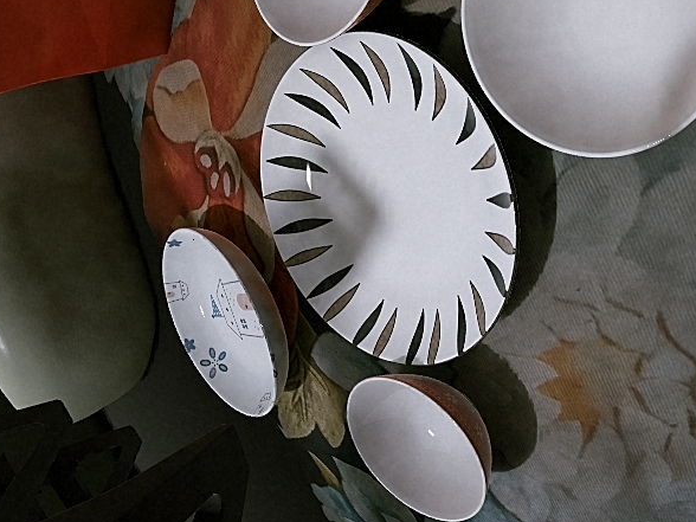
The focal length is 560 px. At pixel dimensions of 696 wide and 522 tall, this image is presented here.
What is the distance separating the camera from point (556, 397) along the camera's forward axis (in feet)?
0.99

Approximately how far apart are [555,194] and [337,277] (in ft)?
0.56

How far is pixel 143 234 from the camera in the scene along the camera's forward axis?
659mm

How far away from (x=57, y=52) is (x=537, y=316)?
42.0 cm

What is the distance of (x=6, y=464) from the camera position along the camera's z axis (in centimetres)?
29.8

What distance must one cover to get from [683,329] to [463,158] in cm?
14.3

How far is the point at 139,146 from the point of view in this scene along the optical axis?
59.4cm

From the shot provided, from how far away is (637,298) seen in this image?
0.24 metres

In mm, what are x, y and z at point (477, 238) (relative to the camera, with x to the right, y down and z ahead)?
(69, -12, 295)

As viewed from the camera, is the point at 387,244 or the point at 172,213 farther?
the point at 172,213

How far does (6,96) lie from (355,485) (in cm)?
58.7

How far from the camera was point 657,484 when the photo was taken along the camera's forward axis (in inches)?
10.55

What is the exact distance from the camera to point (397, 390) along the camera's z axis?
0.37m

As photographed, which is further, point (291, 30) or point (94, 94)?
point (94, 94)

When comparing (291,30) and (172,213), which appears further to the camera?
(172,213)

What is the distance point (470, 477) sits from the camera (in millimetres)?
348

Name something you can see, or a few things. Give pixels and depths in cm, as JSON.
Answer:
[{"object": "white leaf pattern plate", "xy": [417, 266], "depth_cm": 33.6}]

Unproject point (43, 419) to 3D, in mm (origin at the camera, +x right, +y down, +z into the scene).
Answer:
(-161, 77, 254)
